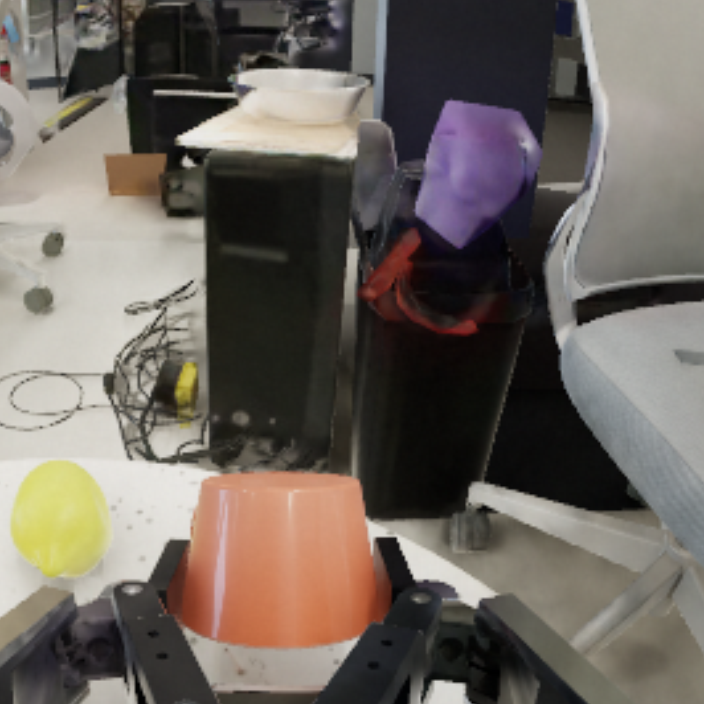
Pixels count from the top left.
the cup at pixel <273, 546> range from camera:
16.1 cm
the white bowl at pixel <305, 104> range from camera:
91.2 cm
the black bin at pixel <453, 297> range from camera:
80.2 cm
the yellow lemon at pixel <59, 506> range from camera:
22.0 cm
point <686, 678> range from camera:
77.0 cm
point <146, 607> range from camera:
13.9 cm
